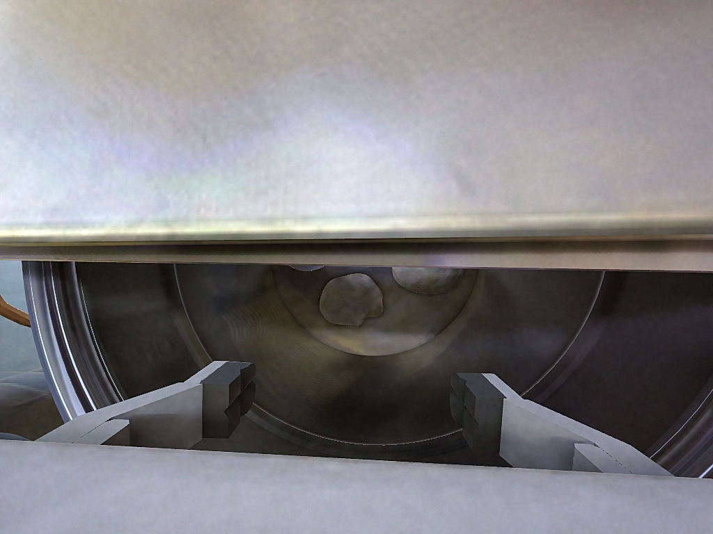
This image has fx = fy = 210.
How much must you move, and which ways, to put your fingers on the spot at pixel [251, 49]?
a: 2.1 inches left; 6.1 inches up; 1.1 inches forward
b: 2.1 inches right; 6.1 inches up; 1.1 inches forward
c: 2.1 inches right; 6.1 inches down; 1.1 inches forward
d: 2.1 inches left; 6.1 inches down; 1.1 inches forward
a
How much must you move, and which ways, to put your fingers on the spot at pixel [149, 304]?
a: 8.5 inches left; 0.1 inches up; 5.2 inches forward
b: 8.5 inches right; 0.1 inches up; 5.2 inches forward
a
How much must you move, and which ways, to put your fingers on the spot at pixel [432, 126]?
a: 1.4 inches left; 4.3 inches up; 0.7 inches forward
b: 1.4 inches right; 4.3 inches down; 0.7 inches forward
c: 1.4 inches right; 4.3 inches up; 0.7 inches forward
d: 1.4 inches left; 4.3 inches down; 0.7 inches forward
c
